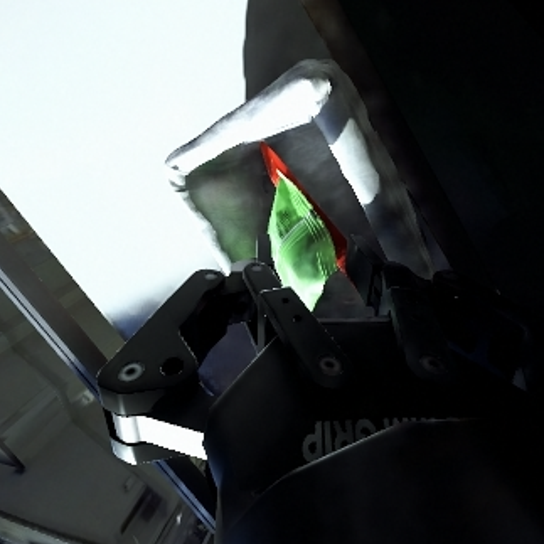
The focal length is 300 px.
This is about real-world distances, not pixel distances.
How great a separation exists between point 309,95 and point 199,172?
0.123 meters

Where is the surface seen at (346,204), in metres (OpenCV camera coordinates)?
(0.060, -0.060, 0.242)

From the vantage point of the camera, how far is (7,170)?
50.6cm

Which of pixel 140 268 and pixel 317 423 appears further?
pixel 140 268

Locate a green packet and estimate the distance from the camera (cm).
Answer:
[297,251], 19.7 cm

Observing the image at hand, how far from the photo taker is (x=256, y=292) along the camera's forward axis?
4.30 inches

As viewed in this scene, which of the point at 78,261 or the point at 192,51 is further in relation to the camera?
the point at 78,261

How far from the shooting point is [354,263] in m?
0.159

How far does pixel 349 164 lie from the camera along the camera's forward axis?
0.150 metres

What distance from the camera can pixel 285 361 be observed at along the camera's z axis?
8.7 cm

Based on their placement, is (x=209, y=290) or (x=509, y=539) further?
(x=209, y=290)

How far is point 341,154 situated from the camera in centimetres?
14.9

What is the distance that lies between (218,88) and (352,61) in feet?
0.389

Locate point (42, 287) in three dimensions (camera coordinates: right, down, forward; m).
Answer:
(-0.526, 0.020, 0.687)

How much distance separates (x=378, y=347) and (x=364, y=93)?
0.714 feet

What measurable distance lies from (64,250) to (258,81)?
1.746 ft

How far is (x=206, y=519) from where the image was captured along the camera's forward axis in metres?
0.912

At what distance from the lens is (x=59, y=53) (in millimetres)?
301
